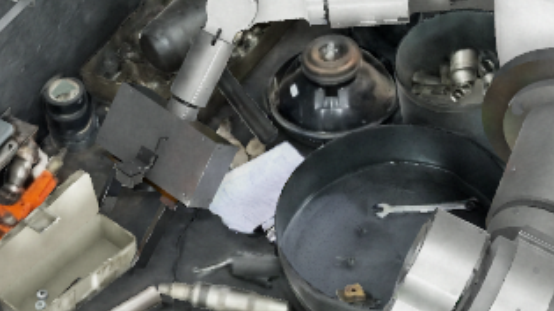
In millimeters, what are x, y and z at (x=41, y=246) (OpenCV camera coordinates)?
(-278, 108, 2612)

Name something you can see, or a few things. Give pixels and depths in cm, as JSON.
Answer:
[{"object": "grey metal rod", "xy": [132, 306], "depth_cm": 258.4}, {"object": "grey rectangular container", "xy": [92, 238], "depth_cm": 268.0}]

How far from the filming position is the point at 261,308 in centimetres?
256.6

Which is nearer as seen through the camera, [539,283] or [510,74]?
[539,283]

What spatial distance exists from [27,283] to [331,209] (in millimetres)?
376

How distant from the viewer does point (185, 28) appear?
2.790 metres

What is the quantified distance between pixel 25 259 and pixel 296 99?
0.405m

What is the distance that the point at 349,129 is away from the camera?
2746 mm

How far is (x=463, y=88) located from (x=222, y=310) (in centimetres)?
41.7

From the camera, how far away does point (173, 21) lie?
2.787 m

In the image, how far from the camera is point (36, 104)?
278.5 centimetres

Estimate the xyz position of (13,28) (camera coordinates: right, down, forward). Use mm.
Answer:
(-321, -154, 2688)

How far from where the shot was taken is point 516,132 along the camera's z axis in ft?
6.513

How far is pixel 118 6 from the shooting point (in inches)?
113.65

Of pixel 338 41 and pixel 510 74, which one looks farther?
pixel 338 41

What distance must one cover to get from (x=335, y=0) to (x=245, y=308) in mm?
374

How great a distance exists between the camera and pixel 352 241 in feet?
8.662

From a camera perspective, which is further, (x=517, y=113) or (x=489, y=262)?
(x=517, y=113)
